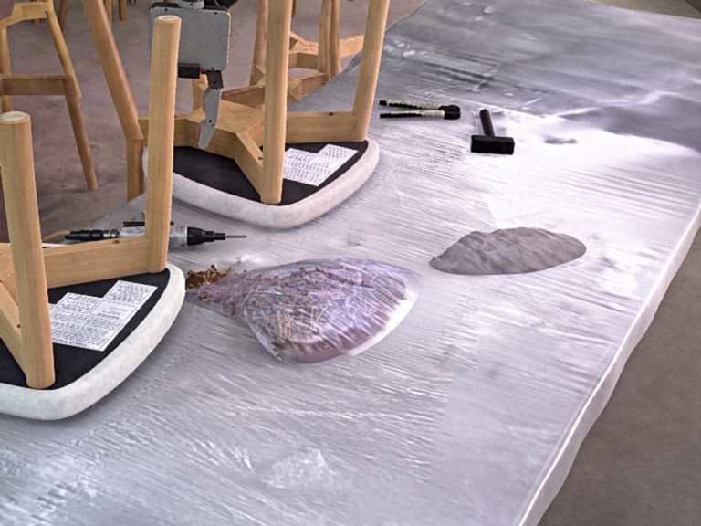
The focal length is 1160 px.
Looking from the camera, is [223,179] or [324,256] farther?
[223,179]

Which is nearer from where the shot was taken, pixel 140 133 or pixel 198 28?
pixel 198 28

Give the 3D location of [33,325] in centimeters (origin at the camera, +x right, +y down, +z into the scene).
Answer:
(-42.4, 8.4, 154.7)

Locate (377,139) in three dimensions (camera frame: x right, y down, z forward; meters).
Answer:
(0.061, -0.280, 2.616)

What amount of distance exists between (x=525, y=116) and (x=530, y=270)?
77.8 cm

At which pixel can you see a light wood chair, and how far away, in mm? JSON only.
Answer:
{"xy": [53, 320], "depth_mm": 1768}

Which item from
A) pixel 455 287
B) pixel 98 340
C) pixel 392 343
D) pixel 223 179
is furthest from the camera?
pixel 223 179

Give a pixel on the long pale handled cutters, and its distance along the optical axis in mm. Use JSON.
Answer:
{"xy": [450, 110], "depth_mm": 2755}

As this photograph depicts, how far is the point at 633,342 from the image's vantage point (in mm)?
2039

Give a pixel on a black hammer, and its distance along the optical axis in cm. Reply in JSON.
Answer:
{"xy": [486, 142], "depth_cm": 256.5}

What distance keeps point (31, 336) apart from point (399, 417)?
1.769ft

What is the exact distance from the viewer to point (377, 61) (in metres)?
2.386

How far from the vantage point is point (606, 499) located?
2.716m

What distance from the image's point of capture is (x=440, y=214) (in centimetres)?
230.4

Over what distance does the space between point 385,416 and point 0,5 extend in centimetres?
116.1

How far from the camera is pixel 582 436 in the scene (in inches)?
71.02

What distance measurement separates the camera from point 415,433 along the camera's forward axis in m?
1.677

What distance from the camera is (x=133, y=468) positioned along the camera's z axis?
157.2cm

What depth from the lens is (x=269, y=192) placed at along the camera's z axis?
7.115ft

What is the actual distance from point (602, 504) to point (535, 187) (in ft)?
2.605
